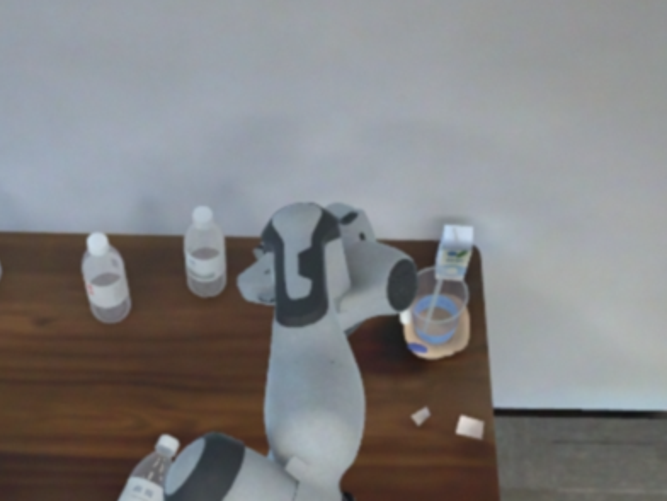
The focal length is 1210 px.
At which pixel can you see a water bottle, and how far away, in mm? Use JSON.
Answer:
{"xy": [108, 302], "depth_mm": 1876}

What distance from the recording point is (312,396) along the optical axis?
124.0 centimetres

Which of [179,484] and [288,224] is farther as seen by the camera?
[288,224]

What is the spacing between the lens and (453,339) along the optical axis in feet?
6.390

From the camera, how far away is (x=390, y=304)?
153.5cm

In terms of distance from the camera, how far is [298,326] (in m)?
1.338

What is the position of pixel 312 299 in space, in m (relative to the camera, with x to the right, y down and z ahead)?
(-0.024, 0.055, 1.357)

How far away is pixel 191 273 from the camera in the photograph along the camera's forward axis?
1.919 m

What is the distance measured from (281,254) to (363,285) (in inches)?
5.58

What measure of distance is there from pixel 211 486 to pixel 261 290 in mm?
514

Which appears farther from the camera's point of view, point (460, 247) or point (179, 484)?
point (460, 247)

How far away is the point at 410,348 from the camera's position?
190.8cm

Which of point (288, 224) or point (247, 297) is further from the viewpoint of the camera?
point (247, 297)

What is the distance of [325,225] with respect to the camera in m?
1.487

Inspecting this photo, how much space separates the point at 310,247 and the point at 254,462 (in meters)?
0.329

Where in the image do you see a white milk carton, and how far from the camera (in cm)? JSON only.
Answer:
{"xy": [450, 251], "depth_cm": 194.1}

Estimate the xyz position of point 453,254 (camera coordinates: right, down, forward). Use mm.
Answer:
(194, 7, 1950)

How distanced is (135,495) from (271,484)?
1.956 feet

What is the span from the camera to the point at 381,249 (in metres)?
1.564
